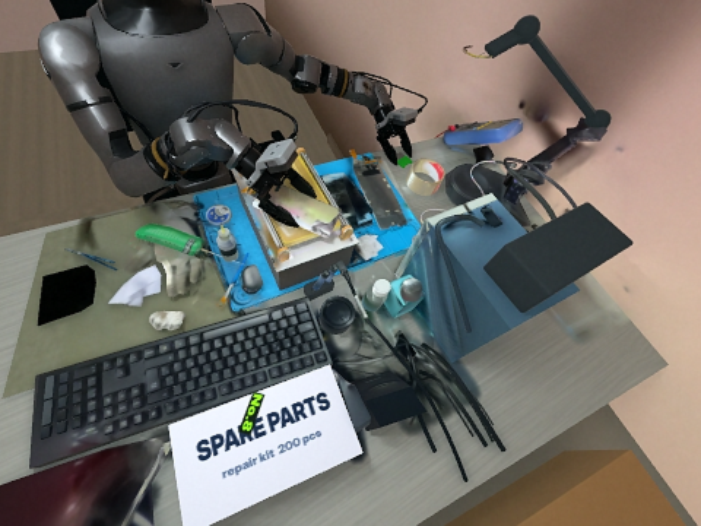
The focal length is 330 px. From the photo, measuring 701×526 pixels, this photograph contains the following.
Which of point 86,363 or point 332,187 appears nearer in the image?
point 86,363

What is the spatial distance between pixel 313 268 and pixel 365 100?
1.553 feet

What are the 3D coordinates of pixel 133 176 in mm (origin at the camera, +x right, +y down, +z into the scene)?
(-352, -141, 521)

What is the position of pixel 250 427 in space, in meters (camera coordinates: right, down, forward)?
(-0.141, 0.231, 0.460)

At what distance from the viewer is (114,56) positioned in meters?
0.480

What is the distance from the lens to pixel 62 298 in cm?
57.0

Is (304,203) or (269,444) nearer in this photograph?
(269,444)

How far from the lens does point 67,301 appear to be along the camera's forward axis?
568 millimetres

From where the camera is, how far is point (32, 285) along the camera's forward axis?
0.579 m

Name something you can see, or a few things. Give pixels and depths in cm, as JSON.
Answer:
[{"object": "black speaker", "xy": [383, 389], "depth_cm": 52.2}, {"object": "olive desk mat", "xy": [124, 325], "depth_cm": 57.2}, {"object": "black keyboard", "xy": [213, 363], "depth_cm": 55.0}, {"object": "glove", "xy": [175, 272], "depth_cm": 63.0}, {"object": "blue silicone repair mat", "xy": [240, 300], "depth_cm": 62.9}]

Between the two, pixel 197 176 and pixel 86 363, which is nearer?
pixel 86 363

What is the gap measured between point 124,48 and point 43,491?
64.1cm

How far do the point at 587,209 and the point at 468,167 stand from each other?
413 mm

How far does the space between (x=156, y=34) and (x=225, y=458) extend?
62.5cm

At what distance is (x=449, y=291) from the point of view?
56.5cm

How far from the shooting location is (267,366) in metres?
0.560

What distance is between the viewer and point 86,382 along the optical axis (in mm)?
507

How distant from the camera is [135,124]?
0.587m
